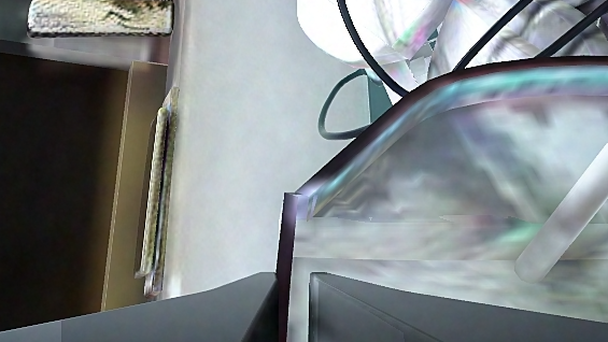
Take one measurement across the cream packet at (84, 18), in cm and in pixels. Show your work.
True size ~ 14.6 cm
Edge pixels: (28, 18), (174, 18)
Size in the image = 174 - 28 = 146 px
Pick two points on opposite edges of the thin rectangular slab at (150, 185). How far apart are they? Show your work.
True size ~ 14.3 cm
Edge pixels: (141, 277), (158, 110)
Size in the image = sqrt((158 - 141)**2 + (277 - 110)**2) = 168 px
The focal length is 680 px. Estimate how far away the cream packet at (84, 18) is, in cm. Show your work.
Distance = focal length * true size / size in the image = 680 * 14.6 / 146 = 68.0 cm
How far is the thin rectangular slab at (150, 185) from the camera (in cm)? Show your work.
Distance = focal length * true size / size in the image = 680 * 14.3 / 168 = 57.9 cm
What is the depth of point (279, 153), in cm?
61.9
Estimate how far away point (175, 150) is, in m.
0.591
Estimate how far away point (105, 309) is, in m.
0.609
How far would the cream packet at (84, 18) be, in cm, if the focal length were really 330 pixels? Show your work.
Distance = focal length * true size / size in the image = 330 * 14.6 / 146 = 33.0 cm
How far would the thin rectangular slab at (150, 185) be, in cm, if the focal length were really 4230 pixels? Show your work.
Distance = focal length * true size / size in the image = 4230 * 14.3 / 168 = 360.1 cm
